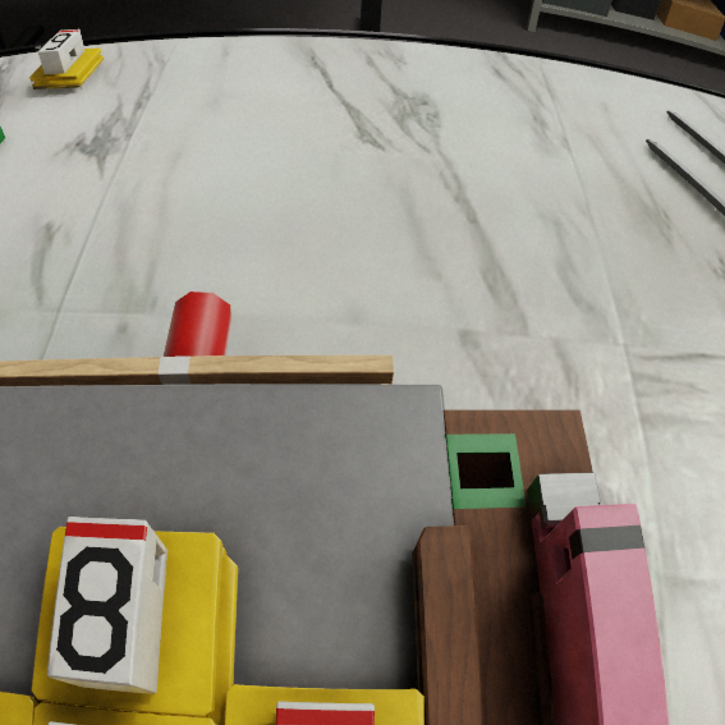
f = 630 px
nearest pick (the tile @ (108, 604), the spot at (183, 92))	tile @ (108, 604)
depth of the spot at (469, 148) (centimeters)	40.5
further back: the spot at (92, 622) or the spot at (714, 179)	spot at (714, 179)
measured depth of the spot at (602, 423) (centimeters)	29.2
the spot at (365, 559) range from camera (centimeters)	16.6
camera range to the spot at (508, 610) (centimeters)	15.9
